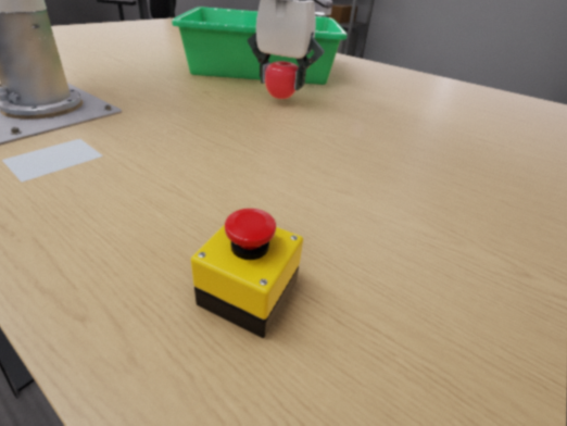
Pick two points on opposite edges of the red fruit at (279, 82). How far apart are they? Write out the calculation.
Real size ≈ 7.7 cm
Edges: (277, 98), (283, 61)
Size in pixels = √((283 - 277)² + (98 - 61)²) = 37 px
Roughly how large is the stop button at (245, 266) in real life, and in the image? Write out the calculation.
Real size ≈ 8.5 cm
Edges: (205, 243), (290, 292)
Size in pixels = √((290 - 205)² + (292 - 243)²) = 98 px
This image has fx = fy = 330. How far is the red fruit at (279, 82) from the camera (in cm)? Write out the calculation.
Depth = focal length · real size / size in pixels = 330 · 7.7 / 37 = 68.7 cm
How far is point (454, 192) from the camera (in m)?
0.47
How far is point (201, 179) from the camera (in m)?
0.45
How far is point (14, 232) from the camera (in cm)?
34.1
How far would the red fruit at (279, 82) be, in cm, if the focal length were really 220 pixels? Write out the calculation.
Depth = focal length · real size / size in pixels = 220 · 7.7 / 37 = 45.8 cm
